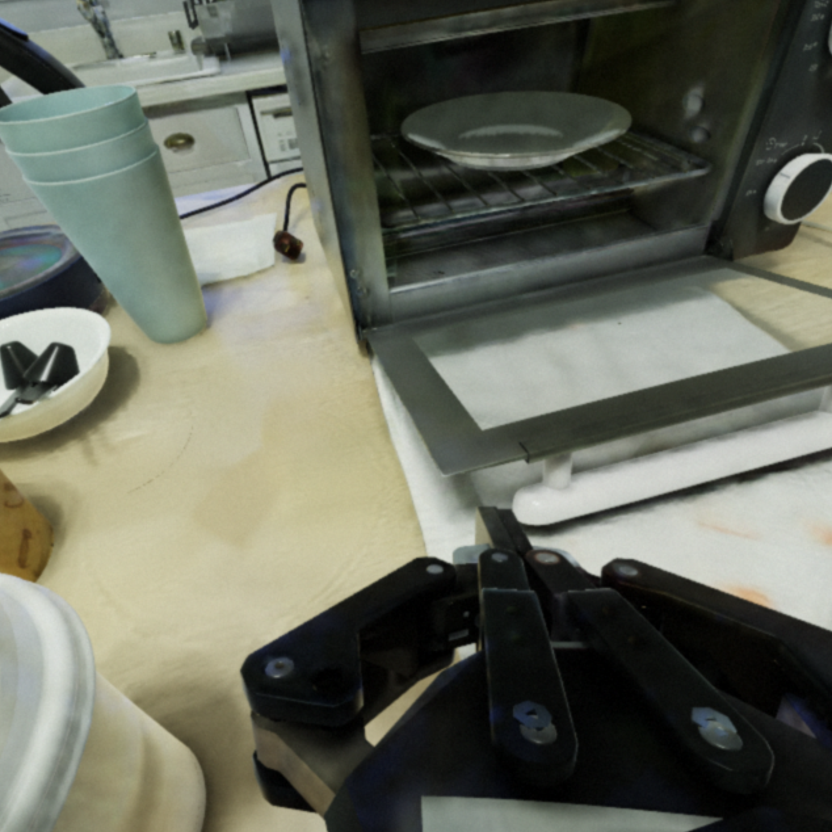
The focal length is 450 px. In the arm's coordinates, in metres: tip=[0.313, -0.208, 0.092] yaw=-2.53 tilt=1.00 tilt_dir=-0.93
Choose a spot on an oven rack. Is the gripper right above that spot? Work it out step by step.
Oven rack: pixel (694, 159)
Spot straight below the gripper: (480, 599)
Gap right in the image ≈ 0.181 m
Gap up in the image ≈ 0.304 m
Image right, in the arm's axes = (cos(yaw), sin(yaw)) = (cos(-2.53), sin(-2.53)) = (-0.819, -0.574)
Image up, in the arm's axes = (-sin(yaw), cos(yaw)) = (0.574, -0.819)
Move = gap right * image right + gap up * image up = 0.181 * (-0.819, -0.574) + 0.304 * (0.574, -0.819) = (0.026, -0.353) m
Goal = tip + move = (0.313, -0.208) + (0.026, -0.353) = (0.339, -0.561) m
Distance to move = sqrt(0.026^2 + (-0.353)^2) = 0.354 m
Lined up (within 0.02 m)? 0.354 >= 0.02, so no
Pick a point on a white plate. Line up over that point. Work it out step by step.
White plate: pixel (528, 142)
Spot straight below the gripper: (480, 599)
Gap right in the image ≈ 0.066 m
Gap up in the image ≈ 0.341 m
Image right, in the arm's axes = (cos(yaw), sin(yaw)) = (cos(-2.53), sin(-2.53)) = (-0.819, -0.574)
Image up, in the arm's axes = (-sin(yaw), cos(yaw)) = (0.574, -0.819)
Move = gap right * image right + gap up * image up = 0.066 * (-0.819, -0.574) + 0.341 * (0.574, -0.819) = (0.142, -0.317) m
Goal = tip + move = (0.313, -0.208) + (0.142, -0.317) = (0.455, -0.525) m
Distance to move = sqrt(0.142^2 + (-0.317)^2) = 0.347 m
Lined up already (within 0.02 m)? 0.347 >= 0.02, so no
